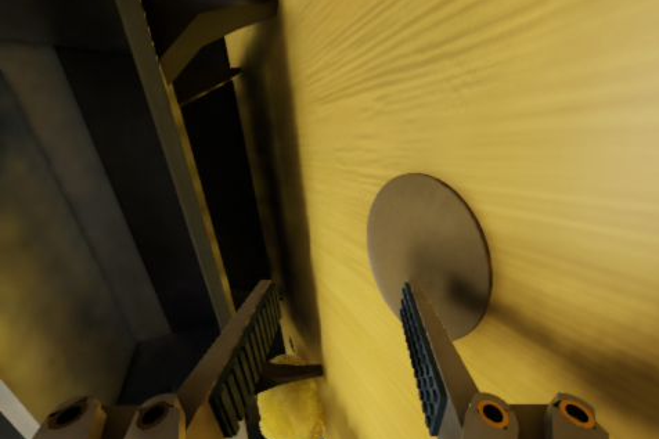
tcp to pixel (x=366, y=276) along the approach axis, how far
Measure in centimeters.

Still 8.2 centimeters.

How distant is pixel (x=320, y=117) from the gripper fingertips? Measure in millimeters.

172 millimeters in a straight line.

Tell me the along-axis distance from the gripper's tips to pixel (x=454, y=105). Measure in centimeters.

2.6 centimeters along the approach axis.

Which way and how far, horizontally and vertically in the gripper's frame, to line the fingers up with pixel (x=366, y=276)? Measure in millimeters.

The gripper should go 17 millimeters right and 42 millimeters down.

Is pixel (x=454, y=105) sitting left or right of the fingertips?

right

